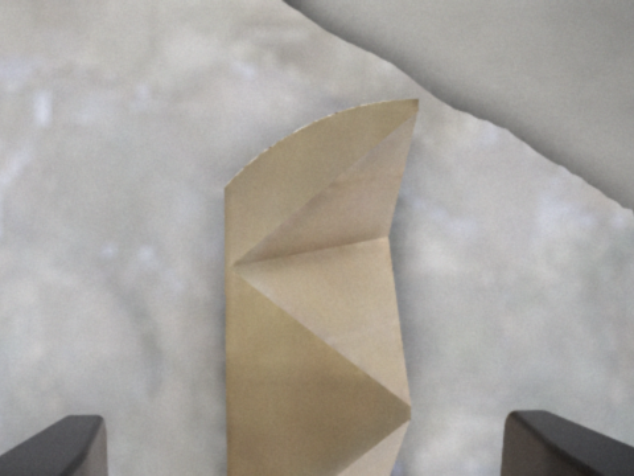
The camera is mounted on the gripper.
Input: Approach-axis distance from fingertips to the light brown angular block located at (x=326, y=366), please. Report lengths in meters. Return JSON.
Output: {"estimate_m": 0.01}
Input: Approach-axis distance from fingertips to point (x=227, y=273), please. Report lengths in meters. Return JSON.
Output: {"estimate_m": 0.01}
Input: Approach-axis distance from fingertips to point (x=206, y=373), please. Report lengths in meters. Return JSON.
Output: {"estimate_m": 0.03}
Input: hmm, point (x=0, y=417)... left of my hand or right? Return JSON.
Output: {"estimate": "left"}
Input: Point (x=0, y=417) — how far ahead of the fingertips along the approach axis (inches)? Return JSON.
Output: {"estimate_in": 1}
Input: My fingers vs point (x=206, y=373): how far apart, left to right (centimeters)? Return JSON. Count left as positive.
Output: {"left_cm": 1}
